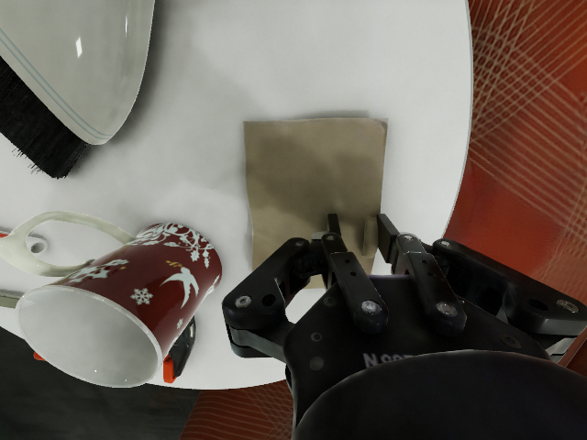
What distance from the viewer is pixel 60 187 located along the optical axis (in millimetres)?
216

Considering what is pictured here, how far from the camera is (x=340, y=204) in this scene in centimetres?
16.1

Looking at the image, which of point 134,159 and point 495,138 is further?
point 495,138

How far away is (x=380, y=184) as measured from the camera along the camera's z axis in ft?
0.491

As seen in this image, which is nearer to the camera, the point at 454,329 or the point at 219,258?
the point at 454,329

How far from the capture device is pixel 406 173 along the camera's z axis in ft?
0.548

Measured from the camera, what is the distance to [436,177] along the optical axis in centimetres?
16.5

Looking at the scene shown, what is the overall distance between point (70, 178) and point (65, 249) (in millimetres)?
87

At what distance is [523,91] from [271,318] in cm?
54.9

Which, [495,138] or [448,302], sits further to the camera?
[495,138]

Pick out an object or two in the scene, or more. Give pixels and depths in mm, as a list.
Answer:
- red floral mug [111,340]: 188 mm

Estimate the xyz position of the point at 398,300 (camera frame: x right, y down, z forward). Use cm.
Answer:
(4.2, 3.2, 8.1)

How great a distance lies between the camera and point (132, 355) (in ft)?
0.598

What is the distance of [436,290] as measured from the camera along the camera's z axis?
0.075 m

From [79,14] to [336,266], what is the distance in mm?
197

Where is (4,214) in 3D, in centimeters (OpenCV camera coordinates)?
(-28.6, -0.6, 23.7)

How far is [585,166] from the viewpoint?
366mm

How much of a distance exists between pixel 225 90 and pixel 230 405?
2.841 feet
